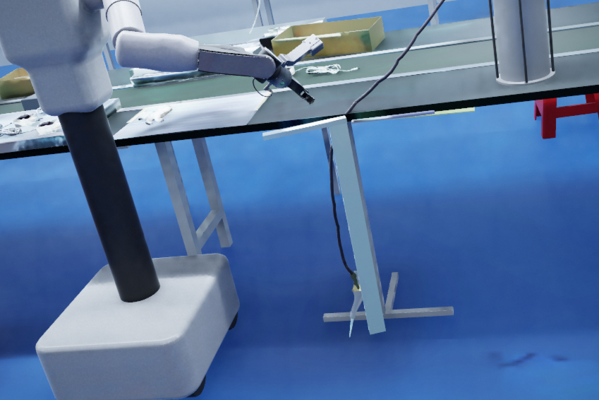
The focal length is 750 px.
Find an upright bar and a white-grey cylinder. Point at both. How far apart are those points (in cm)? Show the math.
Upright bar: pixel (358, 234), depth ≈ 228.9 cm
White-grey cylinder: pixel (532, 68), depth ≈ 212.1 cm
Gap across the image ≈ 69.0 cm
Depth gap = 228.9 - 212.1 = 16.8 cm
Distance = √(gap across the image² + depth gap²) = √(69.0² + 16.8²) = 71.0 cm
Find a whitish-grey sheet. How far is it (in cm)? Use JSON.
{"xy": [194, 110], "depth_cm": 249.1}
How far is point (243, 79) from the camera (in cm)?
278.3
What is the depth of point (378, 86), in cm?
237.6
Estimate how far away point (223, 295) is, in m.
2.46
